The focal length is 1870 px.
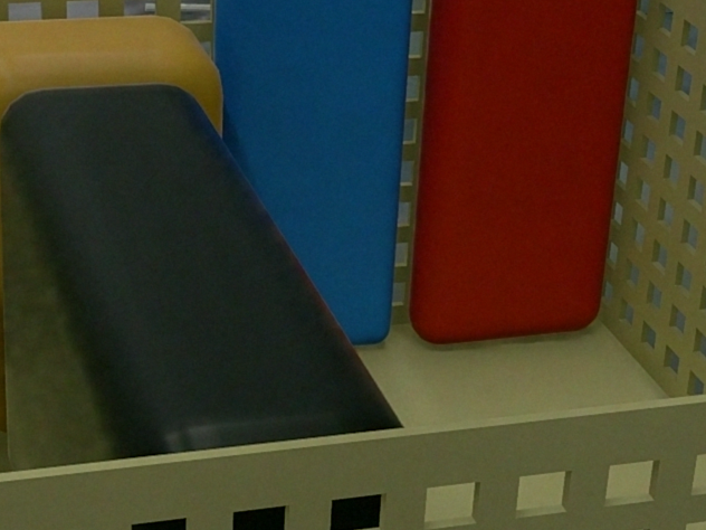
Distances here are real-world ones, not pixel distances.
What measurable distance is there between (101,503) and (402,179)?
0.38 meters

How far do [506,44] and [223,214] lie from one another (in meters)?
0.15

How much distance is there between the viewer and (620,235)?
51.0 cm

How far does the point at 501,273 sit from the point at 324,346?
206 millimetres

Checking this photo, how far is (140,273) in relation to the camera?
317 mm

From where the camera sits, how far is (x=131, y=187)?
0.35 meters

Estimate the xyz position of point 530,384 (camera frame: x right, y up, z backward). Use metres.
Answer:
(0.047, -0.031, -0.492)

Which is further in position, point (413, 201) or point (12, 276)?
point (413, 201)

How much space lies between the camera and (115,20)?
43.7cm

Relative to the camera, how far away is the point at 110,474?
24.6 centimetres

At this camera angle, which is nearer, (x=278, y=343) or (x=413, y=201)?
(x=278, y=343)

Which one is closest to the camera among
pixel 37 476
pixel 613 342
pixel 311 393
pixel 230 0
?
pixel 37 476

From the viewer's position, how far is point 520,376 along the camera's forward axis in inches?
19.51

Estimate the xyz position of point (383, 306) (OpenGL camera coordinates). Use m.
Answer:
(0.008, -0.011, -0.498)

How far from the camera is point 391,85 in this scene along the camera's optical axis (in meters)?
0.47

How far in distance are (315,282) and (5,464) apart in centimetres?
9.6

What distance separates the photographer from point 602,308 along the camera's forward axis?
1.723 ft

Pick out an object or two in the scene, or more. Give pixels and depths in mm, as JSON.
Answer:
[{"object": "red block", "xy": [480, 276], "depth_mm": 496}]
